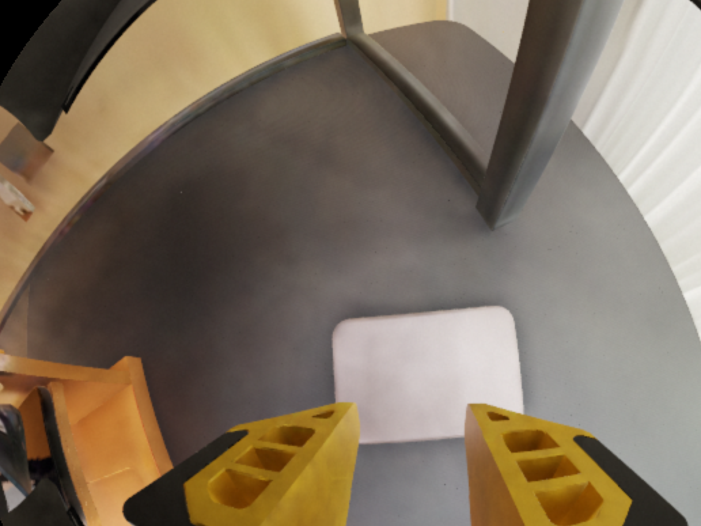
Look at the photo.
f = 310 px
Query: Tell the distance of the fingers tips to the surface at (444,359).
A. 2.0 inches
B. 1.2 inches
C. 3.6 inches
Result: A
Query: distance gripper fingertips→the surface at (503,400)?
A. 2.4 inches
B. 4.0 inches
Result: A
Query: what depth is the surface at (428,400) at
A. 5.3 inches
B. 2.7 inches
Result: A
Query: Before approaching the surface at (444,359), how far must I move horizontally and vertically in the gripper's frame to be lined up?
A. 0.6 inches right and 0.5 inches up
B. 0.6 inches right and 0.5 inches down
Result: B
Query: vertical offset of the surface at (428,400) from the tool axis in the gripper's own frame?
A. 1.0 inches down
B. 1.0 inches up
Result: A
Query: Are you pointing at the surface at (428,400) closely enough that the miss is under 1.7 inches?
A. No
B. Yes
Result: B
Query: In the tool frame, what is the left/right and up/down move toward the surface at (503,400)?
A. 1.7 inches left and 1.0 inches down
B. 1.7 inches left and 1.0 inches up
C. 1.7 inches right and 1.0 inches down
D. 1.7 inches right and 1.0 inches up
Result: C
